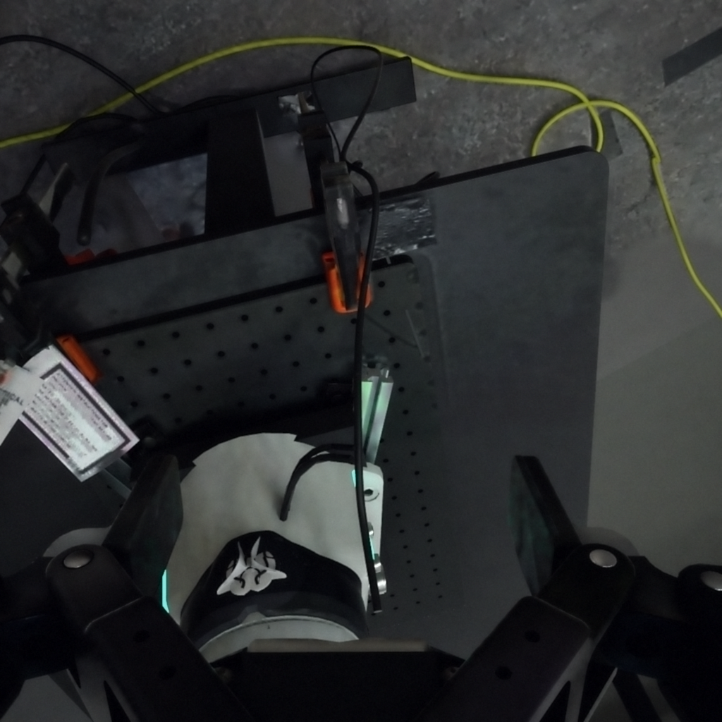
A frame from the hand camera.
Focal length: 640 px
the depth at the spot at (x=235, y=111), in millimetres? 1029 mm
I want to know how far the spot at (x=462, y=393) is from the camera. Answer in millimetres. 561 mm
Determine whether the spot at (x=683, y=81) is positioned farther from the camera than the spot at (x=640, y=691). Yes
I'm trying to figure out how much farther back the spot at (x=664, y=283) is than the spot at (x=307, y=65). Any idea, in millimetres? 398 mm
